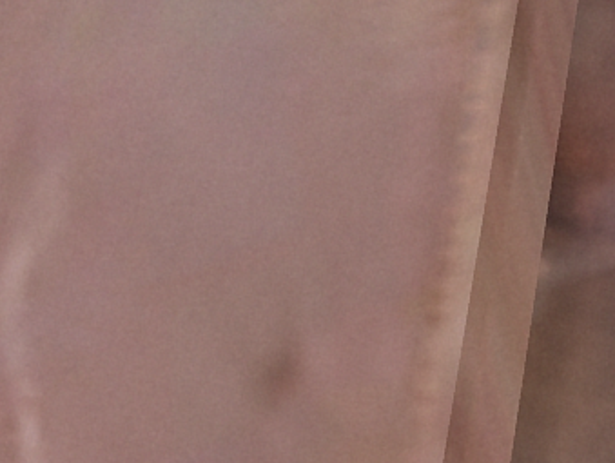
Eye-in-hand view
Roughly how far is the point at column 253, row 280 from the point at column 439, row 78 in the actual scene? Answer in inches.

1.5 in

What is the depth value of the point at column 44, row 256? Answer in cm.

13.0 cm

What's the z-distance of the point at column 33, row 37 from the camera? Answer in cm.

14.8 cm

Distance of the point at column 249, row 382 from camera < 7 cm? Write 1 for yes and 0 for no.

0

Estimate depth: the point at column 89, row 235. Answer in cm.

12.8 cm

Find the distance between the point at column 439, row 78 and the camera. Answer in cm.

11.6 cm

